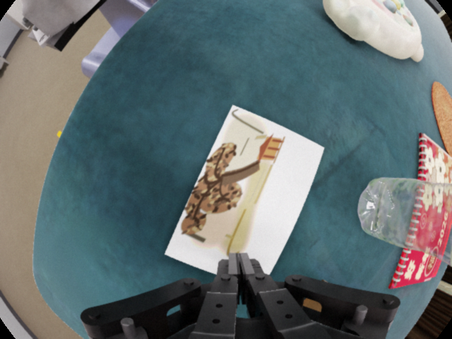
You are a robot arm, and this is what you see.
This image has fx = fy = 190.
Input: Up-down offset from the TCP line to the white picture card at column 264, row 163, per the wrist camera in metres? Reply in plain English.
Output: On the wrist cam picture, the white picture card at column 264, row 163 is away from where the fingers aim, vertically, by 0.078 m up.
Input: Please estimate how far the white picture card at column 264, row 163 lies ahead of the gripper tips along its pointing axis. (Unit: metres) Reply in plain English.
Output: The gripper's remaining advance to be level with the white picture card at column 264, row 163 is 0.028 m.
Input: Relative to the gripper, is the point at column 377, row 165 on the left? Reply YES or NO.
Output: NO
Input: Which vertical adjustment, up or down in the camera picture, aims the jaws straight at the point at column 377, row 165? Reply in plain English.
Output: For pointing at the point at column 377, row 165, the required shift in the wrist image is up.
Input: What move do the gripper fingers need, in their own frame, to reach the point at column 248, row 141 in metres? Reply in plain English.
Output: In gripper coordinates, the offset from the fingertips to the point at column 248, row 141 is 0.010 m right, 0.096 m up and 0.028 m forward.
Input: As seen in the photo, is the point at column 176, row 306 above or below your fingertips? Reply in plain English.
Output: In the photo, the point at column 176, row 306 is below the fingertips.
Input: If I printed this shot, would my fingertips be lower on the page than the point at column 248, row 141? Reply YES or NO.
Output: YES.
